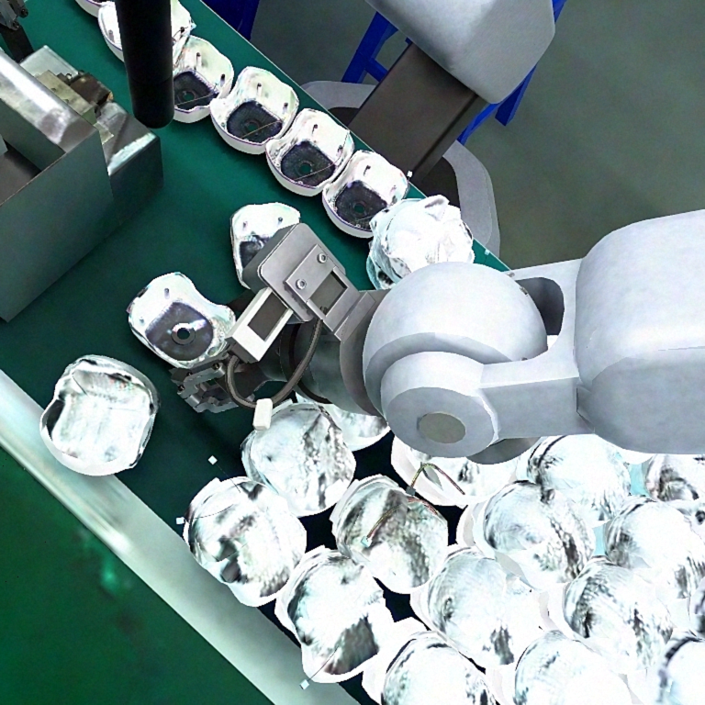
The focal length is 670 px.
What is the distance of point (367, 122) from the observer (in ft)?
3.295

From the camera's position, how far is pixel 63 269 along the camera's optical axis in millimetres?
589

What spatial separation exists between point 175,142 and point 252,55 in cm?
14.0

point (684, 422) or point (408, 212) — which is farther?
point (408, 212)

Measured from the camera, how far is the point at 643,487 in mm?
571

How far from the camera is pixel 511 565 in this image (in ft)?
1.812

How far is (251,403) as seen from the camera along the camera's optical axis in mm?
331

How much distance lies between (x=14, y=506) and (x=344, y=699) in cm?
30.6

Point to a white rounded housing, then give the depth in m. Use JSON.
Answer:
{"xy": [89, 430], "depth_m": 0.498}

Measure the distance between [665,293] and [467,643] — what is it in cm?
31.2

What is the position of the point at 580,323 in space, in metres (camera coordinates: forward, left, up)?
(0.296, -0.101, 0.013)

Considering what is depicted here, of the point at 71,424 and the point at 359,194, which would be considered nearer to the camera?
the point at 71,424

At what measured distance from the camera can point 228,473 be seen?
0.577m

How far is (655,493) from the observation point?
0.556 m

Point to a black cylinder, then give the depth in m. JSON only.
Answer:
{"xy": [153, 84], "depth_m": 0.522}

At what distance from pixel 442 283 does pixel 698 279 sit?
0.358ft

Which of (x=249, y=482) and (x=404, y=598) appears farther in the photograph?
(x=404, y=598)

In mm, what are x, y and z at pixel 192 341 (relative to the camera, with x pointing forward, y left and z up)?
(603, 144, 9)

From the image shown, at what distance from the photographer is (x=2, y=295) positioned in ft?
1.753
